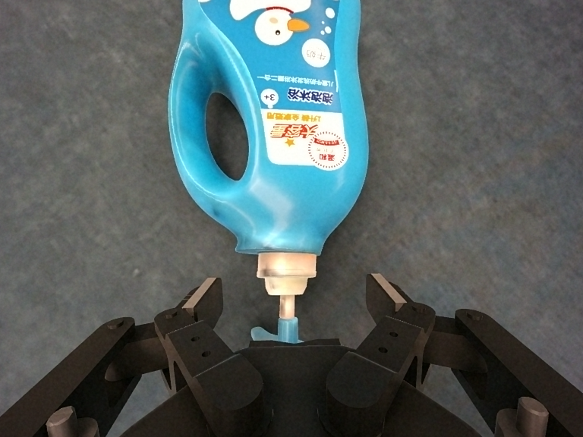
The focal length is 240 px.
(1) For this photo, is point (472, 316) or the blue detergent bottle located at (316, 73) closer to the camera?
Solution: Point (472, 316), by the look of it.
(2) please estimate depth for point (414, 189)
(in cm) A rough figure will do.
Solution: Looks like 21 centimetres.
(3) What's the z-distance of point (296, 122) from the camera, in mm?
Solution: Estimated at 140 millimetres.
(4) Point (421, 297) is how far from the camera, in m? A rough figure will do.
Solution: About 0.19 metres from the camera.
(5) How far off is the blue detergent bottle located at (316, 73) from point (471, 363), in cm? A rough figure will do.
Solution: I get 16 centimetres.
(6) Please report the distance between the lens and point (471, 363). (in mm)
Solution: Roughly 90 millimetres from the viewpoint.
